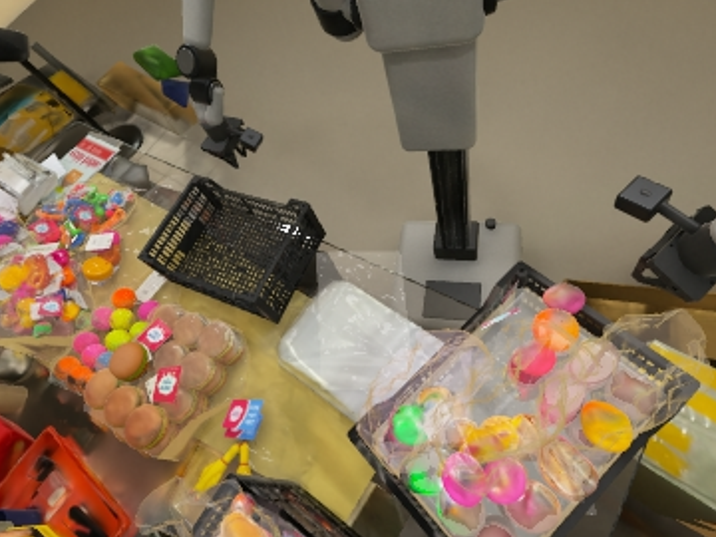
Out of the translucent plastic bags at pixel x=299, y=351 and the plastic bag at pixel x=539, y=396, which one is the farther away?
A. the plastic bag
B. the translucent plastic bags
B
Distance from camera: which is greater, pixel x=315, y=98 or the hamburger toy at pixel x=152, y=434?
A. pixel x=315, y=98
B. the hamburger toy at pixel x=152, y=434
A
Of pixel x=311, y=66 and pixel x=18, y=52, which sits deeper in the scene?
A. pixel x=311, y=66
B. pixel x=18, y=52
A
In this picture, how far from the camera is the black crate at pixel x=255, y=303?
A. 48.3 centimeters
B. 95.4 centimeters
B
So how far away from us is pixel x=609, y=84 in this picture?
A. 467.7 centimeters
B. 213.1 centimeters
B
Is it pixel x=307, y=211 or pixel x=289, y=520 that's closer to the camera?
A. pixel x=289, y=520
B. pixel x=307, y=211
A
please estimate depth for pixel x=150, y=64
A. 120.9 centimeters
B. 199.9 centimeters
B
